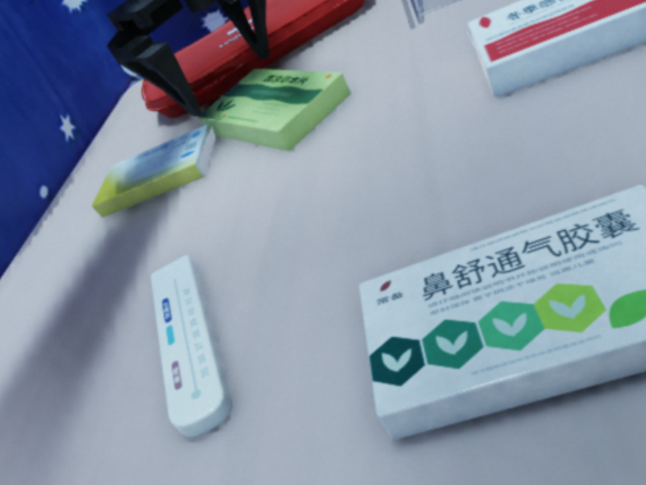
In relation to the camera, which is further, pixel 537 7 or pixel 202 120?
pixel 202 120

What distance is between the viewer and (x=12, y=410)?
358 millimetres

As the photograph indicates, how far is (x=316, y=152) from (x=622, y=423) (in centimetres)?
27.7

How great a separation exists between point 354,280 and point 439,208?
0.205ft

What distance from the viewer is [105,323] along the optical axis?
384mm

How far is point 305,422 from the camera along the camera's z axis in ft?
0.849

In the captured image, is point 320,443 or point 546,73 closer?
point 320,443

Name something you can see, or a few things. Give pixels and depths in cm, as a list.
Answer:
- white thermometer [192,329]: 32.2 cm

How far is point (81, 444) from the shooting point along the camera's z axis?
30.9 centimetres

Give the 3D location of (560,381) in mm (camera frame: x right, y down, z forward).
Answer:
(85, 50, 214)

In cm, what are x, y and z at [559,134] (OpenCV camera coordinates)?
(12.9, -5.9, 32.6)

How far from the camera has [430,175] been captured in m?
0.349

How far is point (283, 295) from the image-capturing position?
12.88 inches

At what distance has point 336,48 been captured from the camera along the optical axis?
55.1cm

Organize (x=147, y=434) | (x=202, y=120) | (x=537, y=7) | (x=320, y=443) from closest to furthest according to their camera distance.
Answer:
(x=320, y=443)
(x=147, y=434)
(x=537, y=7)
(x=202, y=120)

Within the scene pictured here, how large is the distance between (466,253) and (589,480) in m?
0.103

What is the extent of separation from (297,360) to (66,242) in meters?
0.304

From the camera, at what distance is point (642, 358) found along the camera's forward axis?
0.207 metres
